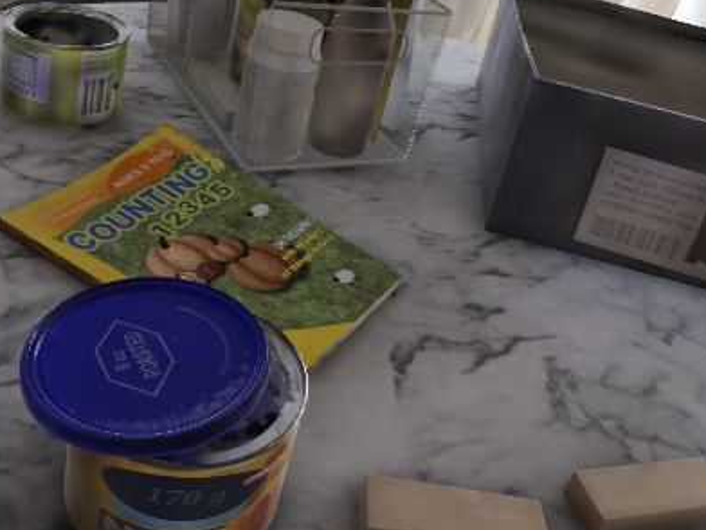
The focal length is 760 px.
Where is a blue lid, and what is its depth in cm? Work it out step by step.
Position in the image: (132, 386)
Edge pixels: (19, 366), (270, 366)
Apparent size = 270 - 19 = 251 px
Physical size ≈ 8.5 cm
Depth = focal length × physical size / apparent size = 760 × 8.5 / 251 = 25.7 cm
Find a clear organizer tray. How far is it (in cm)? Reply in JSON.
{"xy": [208, 4], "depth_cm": 56.3}
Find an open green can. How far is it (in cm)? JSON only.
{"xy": [51, 74], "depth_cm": 51.1}
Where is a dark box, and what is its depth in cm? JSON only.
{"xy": [687, 137], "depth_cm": 49.0}
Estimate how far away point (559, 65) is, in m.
0.786
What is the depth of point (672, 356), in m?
0.461
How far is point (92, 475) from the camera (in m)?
0.256
